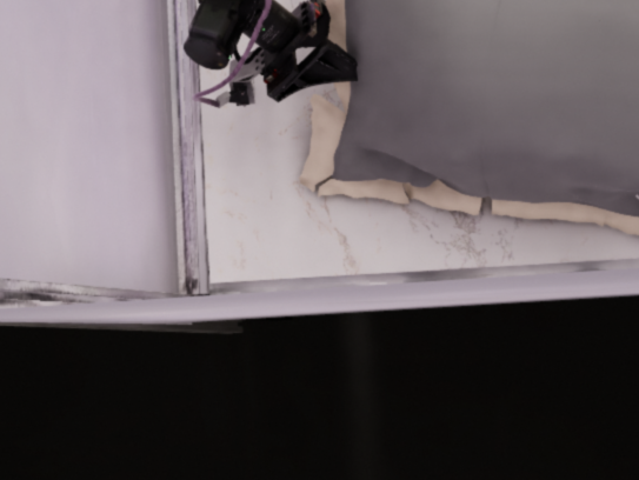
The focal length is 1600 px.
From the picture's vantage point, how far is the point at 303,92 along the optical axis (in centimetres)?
216.0

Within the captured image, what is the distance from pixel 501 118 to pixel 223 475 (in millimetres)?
1229

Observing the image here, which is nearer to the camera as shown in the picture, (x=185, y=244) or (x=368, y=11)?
(x=368, y=11)

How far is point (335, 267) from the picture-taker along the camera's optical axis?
7.013 feet

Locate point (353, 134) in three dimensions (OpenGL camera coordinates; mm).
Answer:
(44, 134, -2041)

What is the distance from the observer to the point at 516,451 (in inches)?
111.85

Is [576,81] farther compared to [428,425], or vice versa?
[428,425]

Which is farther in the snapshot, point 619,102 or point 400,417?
point 400,417

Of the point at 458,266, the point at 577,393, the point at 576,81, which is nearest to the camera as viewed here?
the point at 576,81

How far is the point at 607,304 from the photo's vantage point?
2834mm

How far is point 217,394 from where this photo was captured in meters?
2.929

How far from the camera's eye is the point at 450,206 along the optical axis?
2106mm

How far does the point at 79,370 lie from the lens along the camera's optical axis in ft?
9.746

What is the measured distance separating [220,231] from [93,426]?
0.917m

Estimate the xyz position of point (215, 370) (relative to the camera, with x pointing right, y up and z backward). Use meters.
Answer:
(-0.190, -0.238, -2.932)

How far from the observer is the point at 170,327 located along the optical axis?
7.810 ft

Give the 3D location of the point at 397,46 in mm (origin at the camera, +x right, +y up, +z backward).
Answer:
(93, 231, -1913)

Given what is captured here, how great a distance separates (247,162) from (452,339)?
0.831 metres

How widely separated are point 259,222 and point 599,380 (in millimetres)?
924

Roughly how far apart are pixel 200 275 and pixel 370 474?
81.3 cm

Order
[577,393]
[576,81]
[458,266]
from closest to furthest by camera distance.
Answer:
[576,81] → [458,266] → [577,393]

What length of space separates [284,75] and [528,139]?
31.0cm

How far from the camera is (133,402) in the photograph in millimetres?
2951
